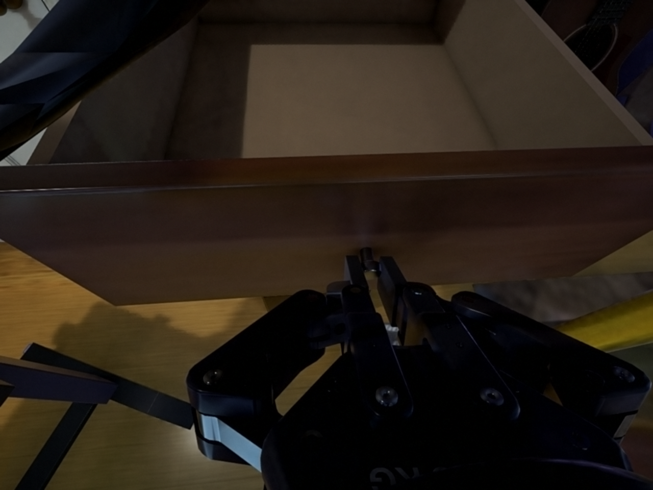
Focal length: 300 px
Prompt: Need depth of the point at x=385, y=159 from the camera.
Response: 13.0 centimeters.

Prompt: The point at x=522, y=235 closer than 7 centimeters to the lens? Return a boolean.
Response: False

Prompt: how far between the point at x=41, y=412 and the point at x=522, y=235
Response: 146.1 centimeters.

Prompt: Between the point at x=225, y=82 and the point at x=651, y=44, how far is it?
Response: 112.9 centimeters.

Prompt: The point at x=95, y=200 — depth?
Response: 12.1 centimeters.

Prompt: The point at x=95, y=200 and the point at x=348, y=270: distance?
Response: 11.3 centimeters.

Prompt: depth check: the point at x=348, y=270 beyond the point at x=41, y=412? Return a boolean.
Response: False

